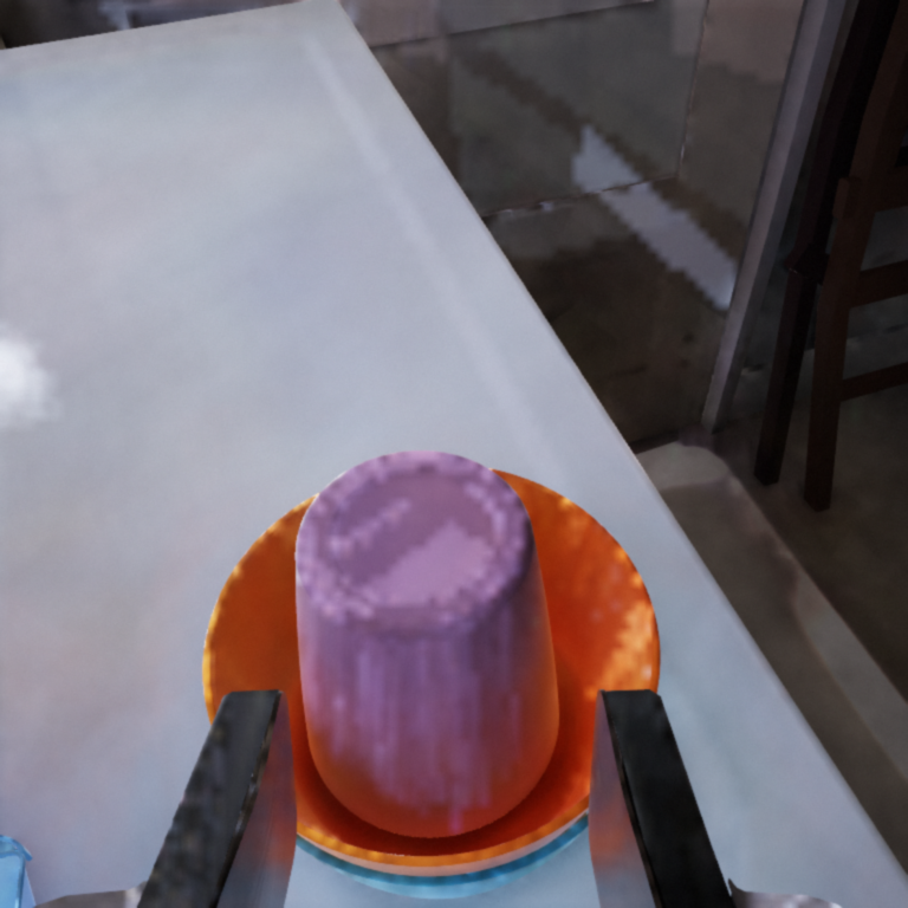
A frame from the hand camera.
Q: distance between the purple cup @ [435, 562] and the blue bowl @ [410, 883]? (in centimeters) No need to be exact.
About 7 centimeters
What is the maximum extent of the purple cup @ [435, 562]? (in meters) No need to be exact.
About 0.11 meters
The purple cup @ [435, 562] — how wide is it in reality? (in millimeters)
About 62 millimeters
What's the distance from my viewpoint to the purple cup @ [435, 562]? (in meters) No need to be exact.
About 0.21 meters
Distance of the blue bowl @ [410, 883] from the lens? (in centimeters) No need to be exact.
About 21 centimeters
